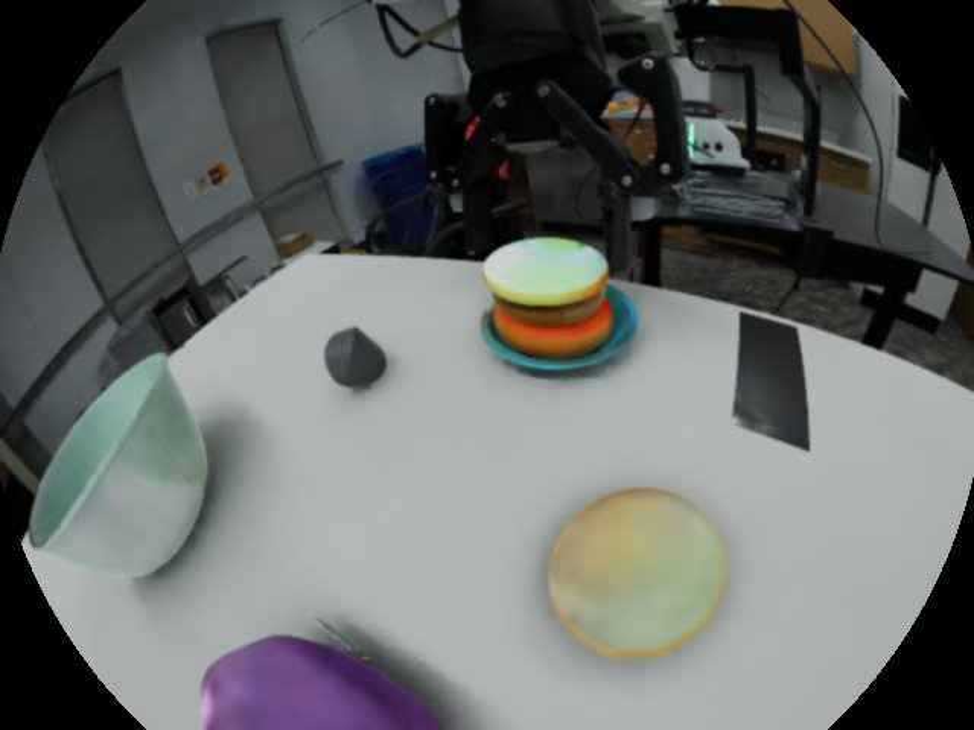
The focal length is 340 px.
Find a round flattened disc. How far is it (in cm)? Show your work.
Position in the image: (545, 272)
Opposite edges: (482, 271), (608, 271)
Apparent span = 608 - 482 = 126 px
Actual span: about 6.8 cm
Distance = focal length * actual span / apparent span = 340 * 6.8 / 126 = 18.3 cm
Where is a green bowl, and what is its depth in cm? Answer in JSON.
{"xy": [149, 491], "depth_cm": 10.4}
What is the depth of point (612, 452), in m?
0.142
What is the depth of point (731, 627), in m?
0.073
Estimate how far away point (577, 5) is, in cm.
8.8
